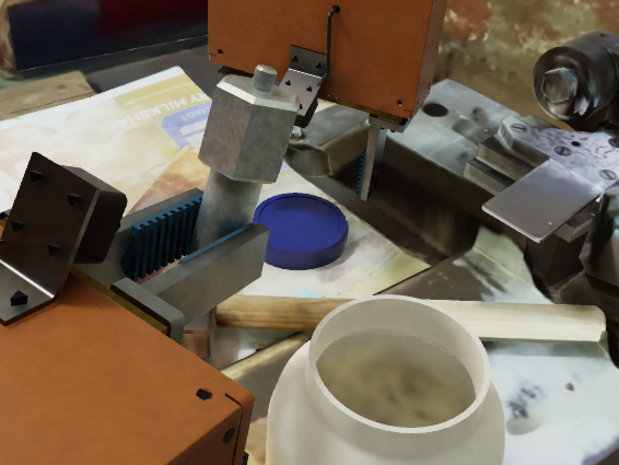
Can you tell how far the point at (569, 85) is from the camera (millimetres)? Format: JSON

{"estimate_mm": 611}

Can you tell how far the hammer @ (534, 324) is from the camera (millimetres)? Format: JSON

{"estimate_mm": 567}

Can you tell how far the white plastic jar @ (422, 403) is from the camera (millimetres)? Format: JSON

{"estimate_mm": 421}

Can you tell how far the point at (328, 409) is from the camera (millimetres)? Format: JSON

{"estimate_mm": 319}

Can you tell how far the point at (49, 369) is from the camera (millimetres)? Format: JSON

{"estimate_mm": 216}

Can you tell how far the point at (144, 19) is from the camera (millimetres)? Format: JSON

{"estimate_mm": 922}

